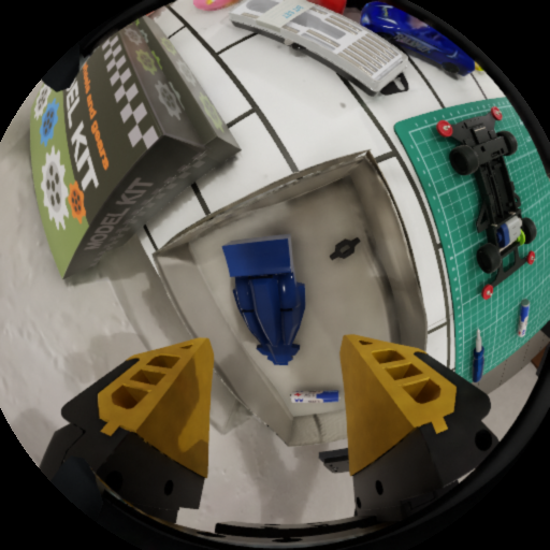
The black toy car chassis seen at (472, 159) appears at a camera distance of 7.9 cm.
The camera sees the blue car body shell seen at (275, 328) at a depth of 15.2 cm.
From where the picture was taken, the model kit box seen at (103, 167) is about 6.9 cm away.
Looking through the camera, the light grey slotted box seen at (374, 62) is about 7.4 cm away.
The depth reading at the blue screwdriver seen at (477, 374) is 13.9 cm.
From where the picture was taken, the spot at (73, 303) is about 11.9 cm away.
